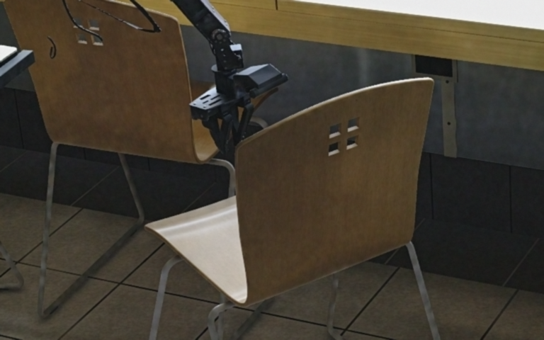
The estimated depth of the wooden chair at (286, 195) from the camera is 3.22 m.
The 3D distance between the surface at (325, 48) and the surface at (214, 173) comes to 0.53 m.
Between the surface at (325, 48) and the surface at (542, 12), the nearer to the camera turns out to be the surface at (542, 12).
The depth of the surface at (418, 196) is 4.46 m.
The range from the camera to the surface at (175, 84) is 3.76 m.
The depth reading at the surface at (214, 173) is 4.74 m.
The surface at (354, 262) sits 3.42 m from the camera.
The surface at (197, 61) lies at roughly 4.60 m from the camera.
